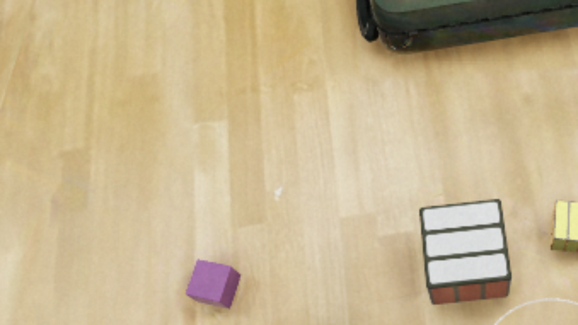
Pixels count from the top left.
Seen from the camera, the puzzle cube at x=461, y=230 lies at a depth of 50 centimeters.
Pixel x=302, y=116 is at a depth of 62 centimeters.
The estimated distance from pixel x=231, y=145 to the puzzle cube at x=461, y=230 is 21 centimeters.
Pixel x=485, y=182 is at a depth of 56 centimeters.
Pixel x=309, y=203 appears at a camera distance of 59 centimeters.
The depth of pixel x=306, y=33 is 65 centimeters.
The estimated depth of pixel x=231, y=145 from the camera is 62 centimeters.
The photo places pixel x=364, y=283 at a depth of 56 centimeters.
